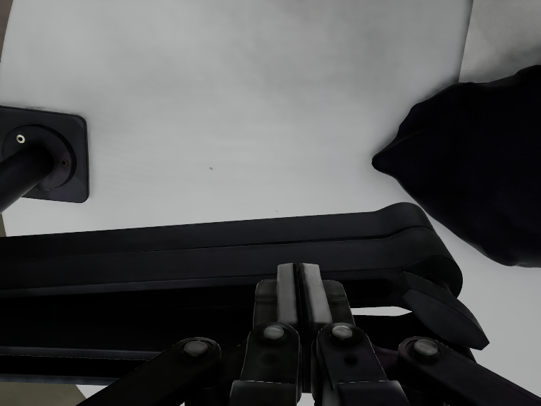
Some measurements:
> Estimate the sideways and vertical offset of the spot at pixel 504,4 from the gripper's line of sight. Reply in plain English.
For the TCP to aim directly at the spot at pixel 504,4, the required in-plane correction is 154 mm to the right and 102 mm up.
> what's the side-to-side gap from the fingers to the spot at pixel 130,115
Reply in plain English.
Compared with the fingertips, the spot at pixel 130,115 sits off to the side by 121 mm to the left.
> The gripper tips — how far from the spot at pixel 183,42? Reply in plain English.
Distance from the fingertips to the spot at pixel 183,42: 258 mm.
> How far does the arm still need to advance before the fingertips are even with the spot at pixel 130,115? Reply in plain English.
To be level with the spot at pixel 130,115, the gripper must still advance 242 mm.
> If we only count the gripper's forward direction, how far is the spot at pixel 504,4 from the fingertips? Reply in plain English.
Along the gripper's pointing direction, the spot at pixel 504,4 lies ahead of the fingertips by 217 mm.
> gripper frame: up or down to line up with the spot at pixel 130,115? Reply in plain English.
In gripper coordinates, the vertical direction toward the spot at pixel 130,115 is up.
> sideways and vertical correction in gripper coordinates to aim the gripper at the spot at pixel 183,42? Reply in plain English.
Aligning the claw with the spot at pixel 183,42 in the tool frame takes 74 mm to the left and 77 mm up.
